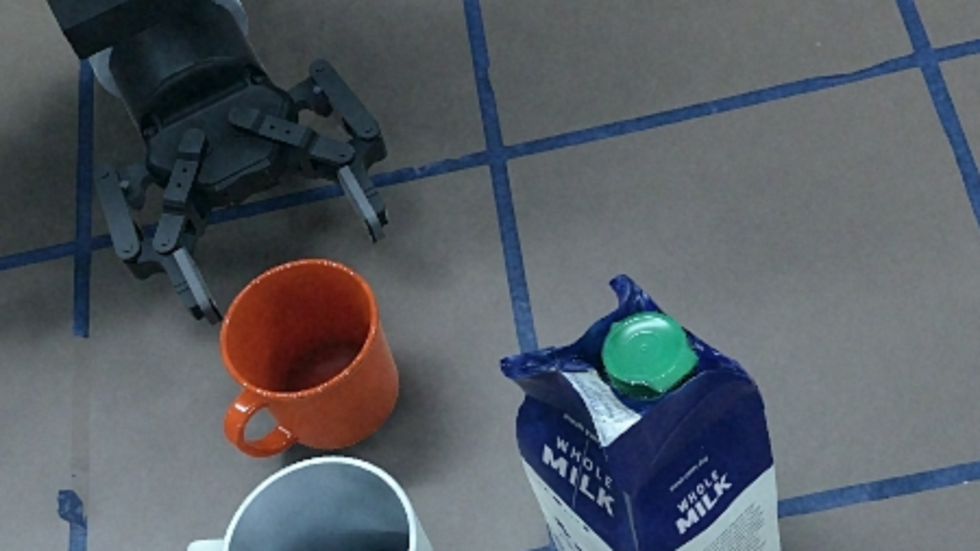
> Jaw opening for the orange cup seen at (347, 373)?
7.8 centimetres
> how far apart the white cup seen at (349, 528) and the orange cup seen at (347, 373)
7.1 centimetres
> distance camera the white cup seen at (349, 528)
68.2 centimetres
